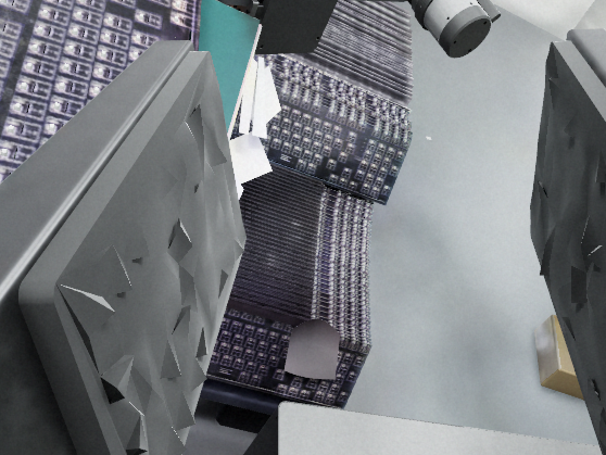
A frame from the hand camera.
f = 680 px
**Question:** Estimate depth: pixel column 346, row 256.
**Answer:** I'd estimate 116.5 cm.

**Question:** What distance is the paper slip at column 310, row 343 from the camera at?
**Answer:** 102.6 cm.

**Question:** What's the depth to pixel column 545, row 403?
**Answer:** I'd estimate 149.8 cm.

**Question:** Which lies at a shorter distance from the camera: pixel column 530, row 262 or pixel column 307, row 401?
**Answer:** Pixel column 307, row 401, it seems.

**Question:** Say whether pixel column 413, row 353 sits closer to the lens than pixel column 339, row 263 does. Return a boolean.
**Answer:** False

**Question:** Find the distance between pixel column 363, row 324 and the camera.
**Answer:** It's about 107.6 cm away.

